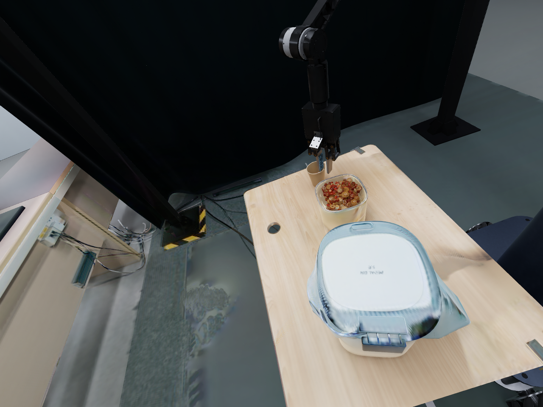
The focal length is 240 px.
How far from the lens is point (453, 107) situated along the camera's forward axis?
162.8 centimetres

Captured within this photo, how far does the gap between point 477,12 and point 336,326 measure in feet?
5.820

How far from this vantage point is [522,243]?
640mm

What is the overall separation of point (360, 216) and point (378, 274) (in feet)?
1.081

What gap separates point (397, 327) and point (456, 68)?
1771 millimetres

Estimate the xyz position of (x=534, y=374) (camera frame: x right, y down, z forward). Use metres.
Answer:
(0.749, 0.489, 0.673)

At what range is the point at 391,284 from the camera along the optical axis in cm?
38.9

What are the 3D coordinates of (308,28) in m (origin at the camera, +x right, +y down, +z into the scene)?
(0.080, -0.375, 0.506)

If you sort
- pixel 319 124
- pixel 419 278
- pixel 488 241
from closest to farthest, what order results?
pixel 419 278
pixel 319 124
pixel 488 241

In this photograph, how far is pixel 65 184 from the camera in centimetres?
137.5

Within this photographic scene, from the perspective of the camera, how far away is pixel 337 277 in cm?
42.2

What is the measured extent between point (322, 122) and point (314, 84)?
0.325 ft

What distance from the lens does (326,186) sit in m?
0.747

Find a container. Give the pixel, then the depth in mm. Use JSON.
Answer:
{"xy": [318, 188], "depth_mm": 765}

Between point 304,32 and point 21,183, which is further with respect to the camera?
point 21,183

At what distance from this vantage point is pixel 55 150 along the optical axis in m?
1.681

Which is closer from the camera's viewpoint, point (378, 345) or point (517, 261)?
point (378, 345)

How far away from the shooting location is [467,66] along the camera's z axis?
144.0cm
